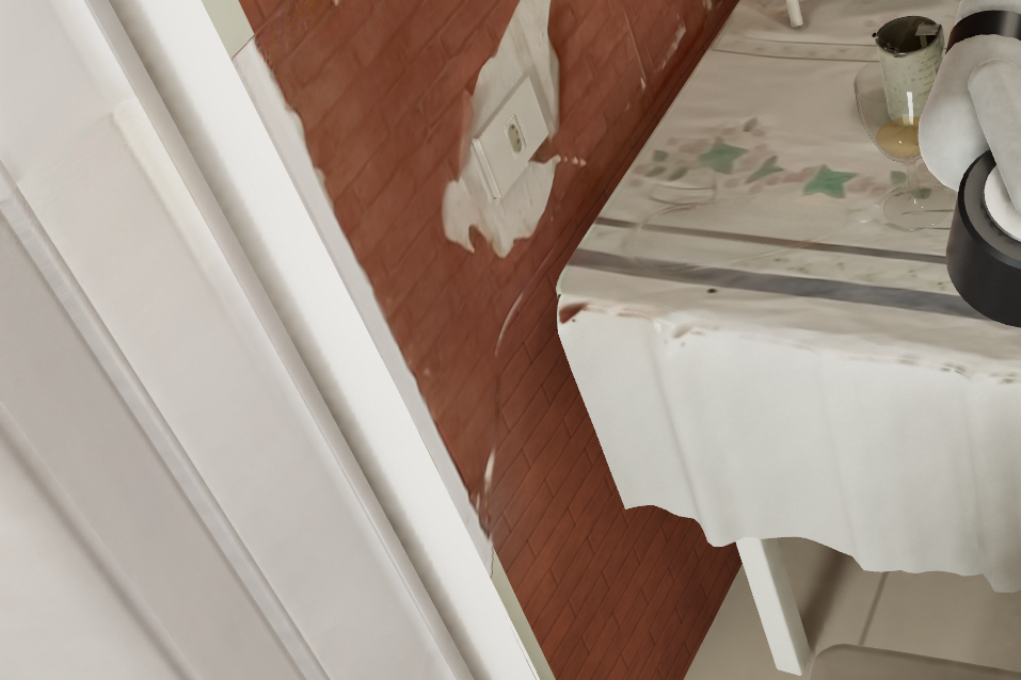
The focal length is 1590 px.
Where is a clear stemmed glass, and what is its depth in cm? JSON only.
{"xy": [887, 120], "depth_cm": 155.5}
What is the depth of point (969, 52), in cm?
91.4
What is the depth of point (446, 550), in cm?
178.2
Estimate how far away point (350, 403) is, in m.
1.65
